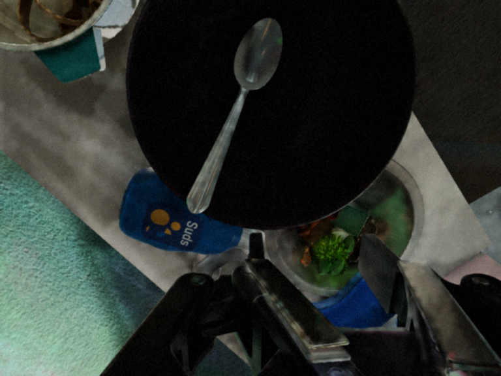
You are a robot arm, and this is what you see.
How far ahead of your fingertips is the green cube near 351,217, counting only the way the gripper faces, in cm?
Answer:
About 18.1 centimeters.
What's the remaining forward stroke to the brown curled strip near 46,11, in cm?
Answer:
About 3.9 centimeters.
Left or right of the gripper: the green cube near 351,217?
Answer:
Right.
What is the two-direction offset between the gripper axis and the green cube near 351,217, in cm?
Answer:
8.4 centimeters to the right; 5.0 centimeters down.
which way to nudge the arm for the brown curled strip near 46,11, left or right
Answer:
Left.
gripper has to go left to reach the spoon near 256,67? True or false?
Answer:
True.
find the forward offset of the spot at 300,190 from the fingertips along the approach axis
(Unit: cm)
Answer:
About 7.9 centimeters.
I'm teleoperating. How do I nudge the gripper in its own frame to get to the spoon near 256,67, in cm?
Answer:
2.6 centimeters to the left; 10.0 centimeters up; 9.0 centimeters forward.
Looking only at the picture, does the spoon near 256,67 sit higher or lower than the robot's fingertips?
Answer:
Higher.
